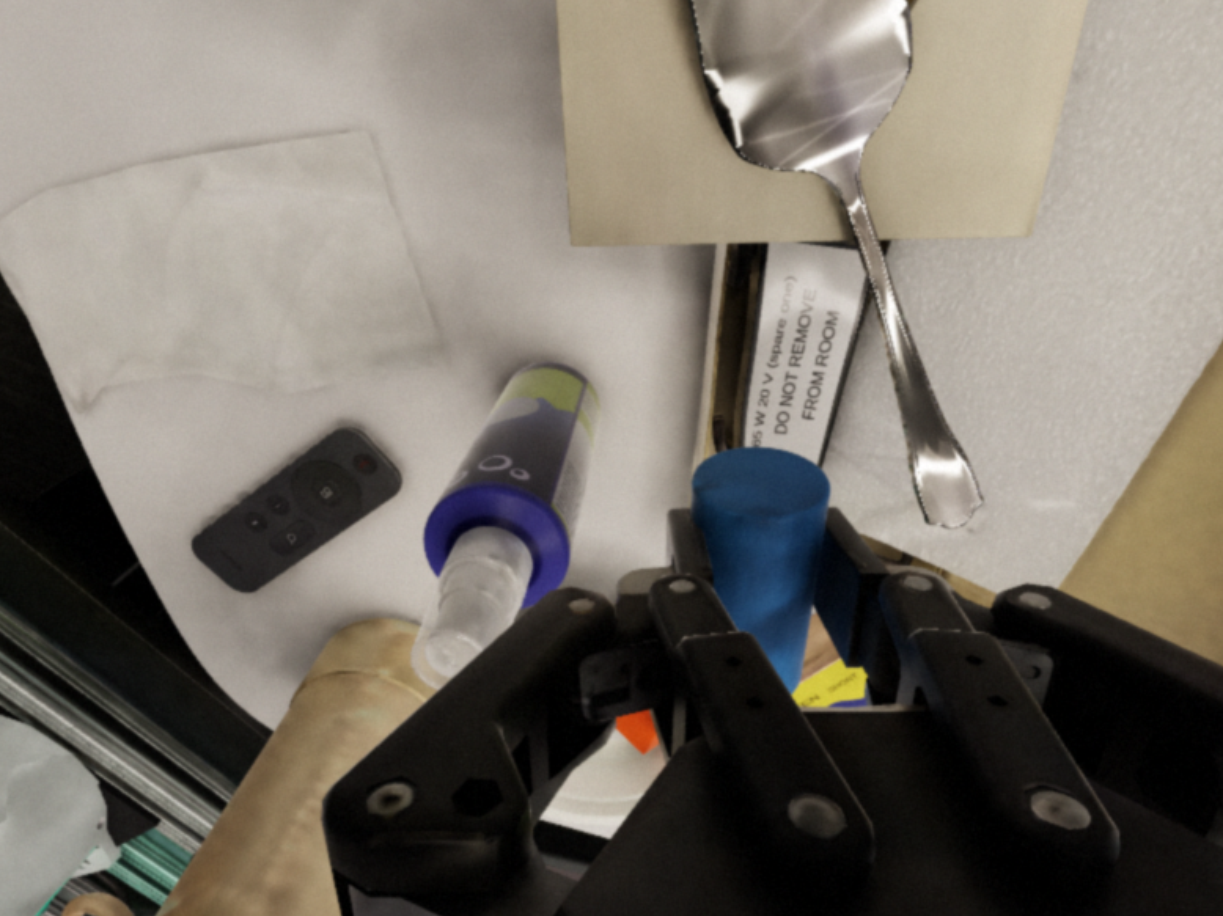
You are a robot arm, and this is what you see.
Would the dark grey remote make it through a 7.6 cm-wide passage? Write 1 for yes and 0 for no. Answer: 1
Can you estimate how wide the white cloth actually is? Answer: 10.4 cm
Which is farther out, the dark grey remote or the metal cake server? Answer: the dark grey remote
